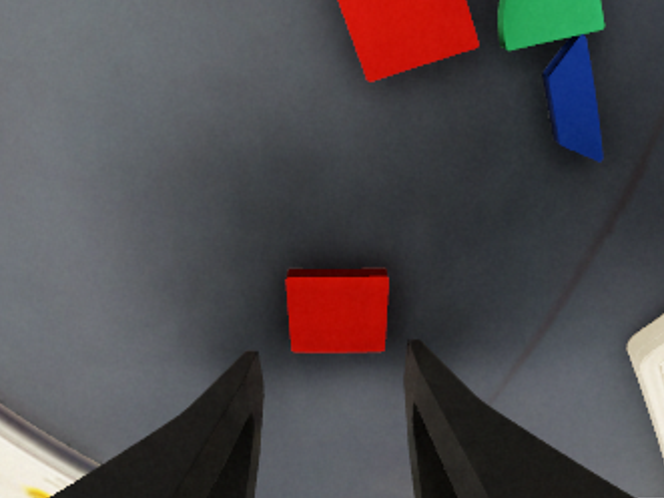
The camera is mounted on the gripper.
To get my fingers lined up with point (x=95, y=73), which way and how far do I move sideways?
left by 2.2 inches

To get my fingers lined up with point (x=442, y=135), which way and how far do I move sideways?
right by 1.0 inches

To get my fingers lined up with point (x=638, y=414), which way and how far do I move sideways?
right by 4.6 inches

Give the along-axis distance from the fingertip plane to point (x=95, y=73).
approximately 0.7 inches

Suppose you drive the end effector forward by 2 inches. Would you still come up short of point (x=638, y=414)? Answer yes or no.
no

Would you say the end effector should go up or down, in its camera view, to point directly at point (x=638, y=414)?
down

what is distance of point (x=442, y=135) to the camera
approximately 4.2 inches

